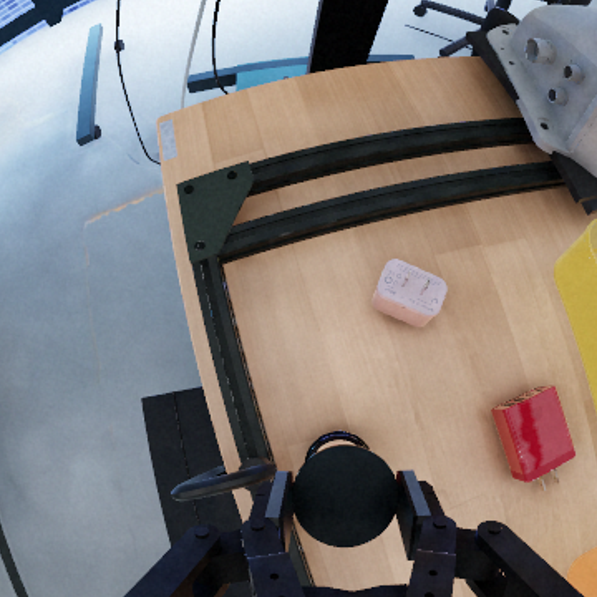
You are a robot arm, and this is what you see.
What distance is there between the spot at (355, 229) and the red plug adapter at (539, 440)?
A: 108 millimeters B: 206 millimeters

B: 206 millimeters

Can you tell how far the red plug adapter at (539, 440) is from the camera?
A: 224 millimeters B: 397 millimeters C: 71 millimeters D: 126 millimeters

A: 224 millimeters

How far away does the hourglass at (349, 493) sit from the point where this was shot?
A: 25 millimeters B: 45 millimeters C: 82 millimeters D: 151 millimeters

D: 151 millimeters

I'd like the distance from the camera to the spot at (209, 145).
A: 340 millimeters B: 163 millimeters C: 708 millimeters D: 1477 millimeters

A: 340 millimeters

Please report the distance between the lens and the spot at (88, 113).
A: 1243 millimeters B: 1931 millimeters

A: 1243 millimeters

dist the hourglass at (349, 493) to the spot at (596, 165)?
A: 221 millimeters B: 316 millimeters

B: 316 millimeters

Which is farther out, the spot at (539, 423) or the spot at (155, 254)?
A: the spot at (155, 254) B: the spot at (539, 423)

A: the spot at (155, 254)

